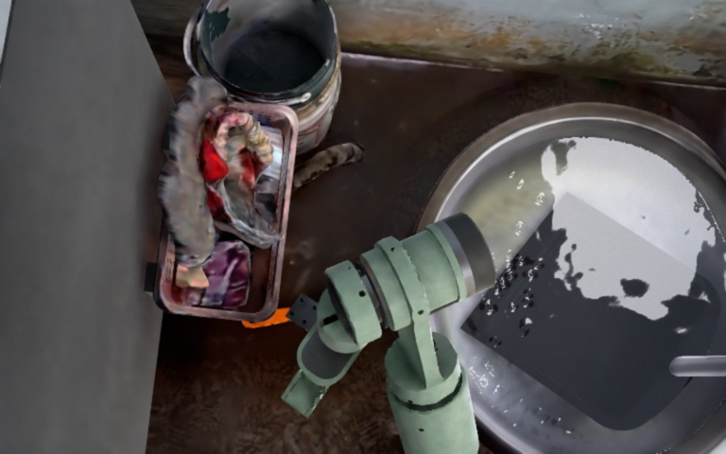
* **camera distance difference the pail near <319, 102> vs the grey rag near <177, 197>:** 24.8 cm
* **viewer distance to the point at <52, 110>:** 59.6 cm
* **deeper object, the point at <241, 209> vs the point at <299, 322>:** The point at <241, 209>
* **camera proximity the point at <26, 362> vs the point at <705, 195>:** The point at <26, 362>
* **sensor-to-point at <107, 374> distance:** 83.0 cm
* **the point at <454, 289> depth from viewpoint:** 54.2 cm
